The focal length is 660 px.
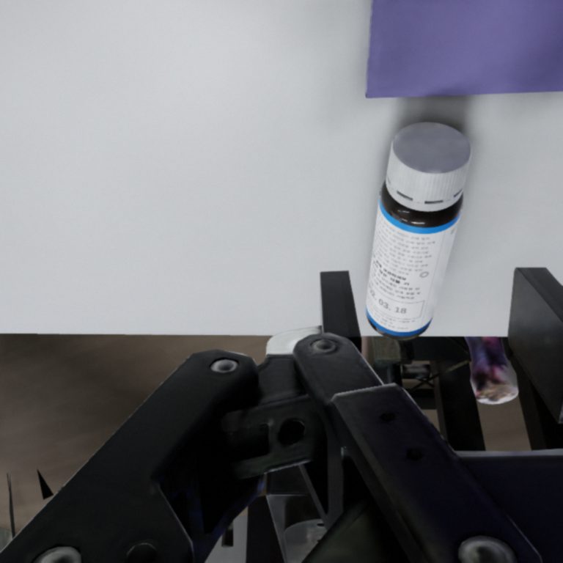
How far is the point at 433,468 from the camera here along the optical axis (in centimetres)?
8.3

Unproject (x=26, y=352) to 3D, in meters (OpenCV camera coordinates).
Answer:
(-0.663, 0.184, 1.707)

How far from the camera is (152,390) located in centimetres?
186.5

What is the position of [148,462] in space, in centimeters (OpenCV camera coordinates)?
(-1.9, 2.6, 9.3)

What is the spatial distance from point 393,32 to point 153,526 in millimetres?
126

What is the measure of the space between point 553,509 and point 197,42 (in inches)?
5.21

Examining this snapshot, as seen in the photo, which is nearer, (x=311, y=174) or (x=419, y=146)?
(x=419, y=146)

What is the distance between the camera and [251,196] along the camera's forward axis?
8.16 inches

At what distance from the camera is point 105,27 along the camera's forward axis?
16.1 centimetres

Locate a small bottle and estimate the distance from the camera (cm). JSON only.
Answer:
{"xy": [412, 289], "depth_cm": 20.5}

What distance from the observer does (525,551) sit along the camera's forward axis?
0.070 m

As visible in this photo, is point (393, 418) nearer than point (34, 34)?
Yes

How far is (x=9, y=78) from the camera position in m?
0.173

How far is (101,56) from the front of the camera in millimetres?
168

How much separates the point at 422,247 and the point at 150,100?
8.6 centimetres

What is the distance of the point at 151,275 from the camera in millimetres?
240

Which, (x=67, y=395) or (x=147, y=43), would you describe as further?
(x=67, y=395)

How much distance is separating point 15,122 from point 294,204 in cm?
8.5
